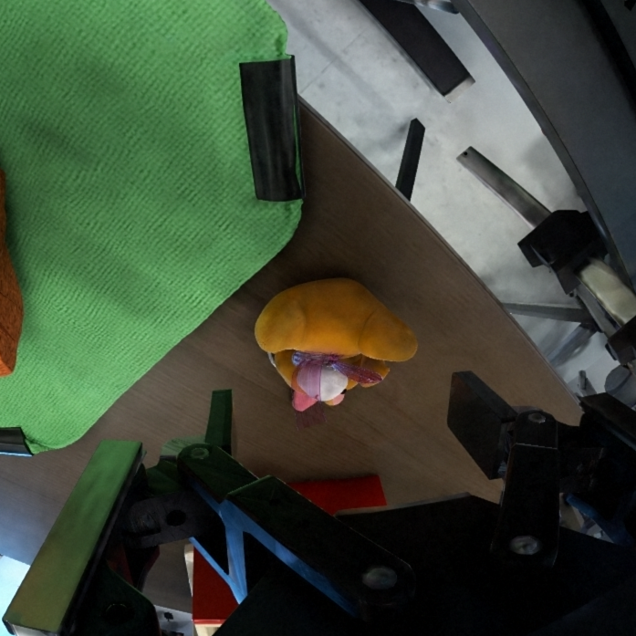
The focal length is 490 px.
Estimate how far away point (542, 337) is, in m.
1.257
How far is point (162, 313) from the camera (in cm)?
19.7
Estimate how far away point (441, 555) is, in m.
0.074
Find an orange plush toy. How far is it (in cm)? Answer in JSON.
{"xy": [333, 343], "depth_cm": 17.7}
